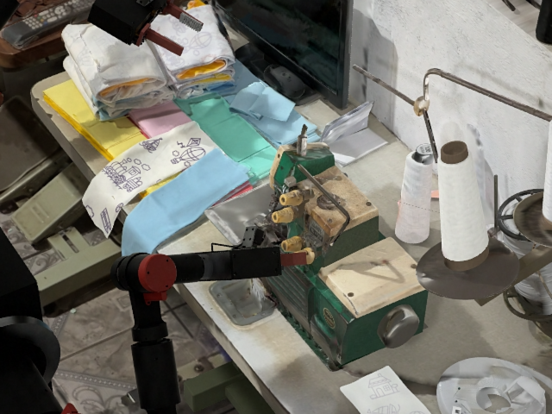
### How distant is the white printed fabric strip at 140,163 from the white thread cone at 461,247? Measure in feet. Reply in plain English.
The distance separating the white thread cone at 461,247 and the white printed fabric strip at 140,163 is roughly 3 feet.

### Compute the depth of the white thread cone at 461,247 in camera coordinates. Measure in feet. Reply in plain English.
In this image, the depth of the white thread cone at 461,247 is roughly 7 feet.

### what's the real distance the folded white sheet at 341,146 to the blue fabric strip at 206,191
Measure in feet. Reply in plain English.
The folded white sheet at 341,146 and the blue fabric strip at 206,191 sit about 1 foot from each other.

